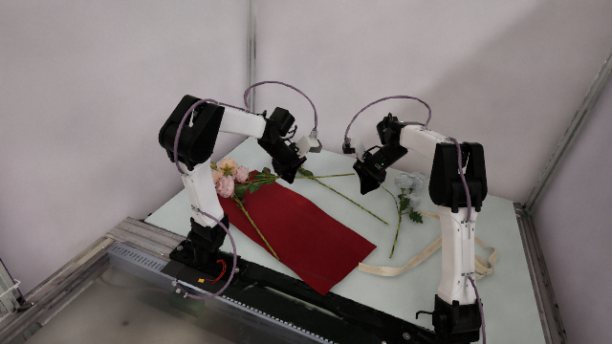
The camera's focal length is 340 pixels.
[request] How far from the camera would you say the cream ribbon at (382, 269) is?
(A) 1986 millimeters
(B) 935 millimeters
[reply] B
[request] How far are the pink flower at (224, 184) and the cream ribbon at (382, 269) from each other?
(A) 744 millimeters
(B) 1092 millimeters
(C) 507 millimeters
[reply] C
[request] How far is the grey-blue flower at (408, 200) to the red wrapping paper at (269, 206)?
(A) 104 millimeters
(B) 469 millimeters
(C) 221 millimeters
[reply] B
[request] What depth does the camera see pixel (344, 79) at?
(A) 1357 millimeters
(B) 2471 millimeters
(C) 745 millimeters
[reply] A
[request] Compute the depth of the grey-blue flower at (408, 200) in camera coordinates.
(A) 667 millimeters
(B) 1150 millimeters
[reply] B
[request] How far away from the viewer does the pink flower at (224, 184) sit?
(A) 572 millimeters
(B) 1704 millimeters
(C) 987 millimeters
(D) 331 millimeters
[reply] C
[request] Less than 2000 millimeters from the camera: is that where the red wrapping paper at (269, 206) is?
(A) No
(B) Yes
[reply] B
